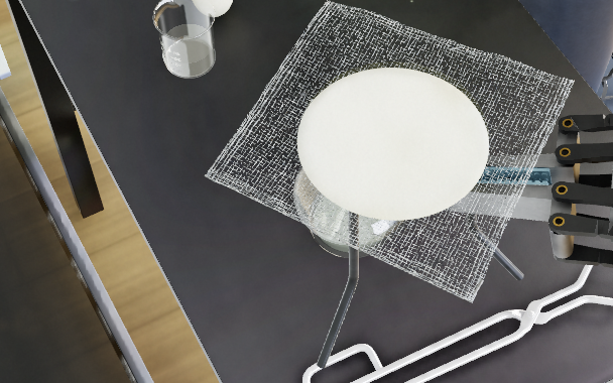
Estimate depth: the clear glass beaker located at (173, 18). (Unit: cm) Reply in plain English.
Approximately 94.7 cm.
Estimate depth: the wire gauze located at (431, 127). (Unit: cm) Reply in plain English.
Approximately 59.0 cm.
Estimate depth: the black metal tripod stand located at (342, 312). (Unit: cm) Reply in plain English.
Approximately 65.5 cm.
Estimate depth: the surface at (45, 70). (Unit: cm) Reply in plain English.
Approximately 141.8 cm.
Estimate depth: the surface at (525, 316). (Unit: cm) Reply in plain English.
Approximately 82.3 cm.
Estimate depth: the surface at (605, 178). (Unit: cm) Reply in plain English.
Approximately 62.4 cm.
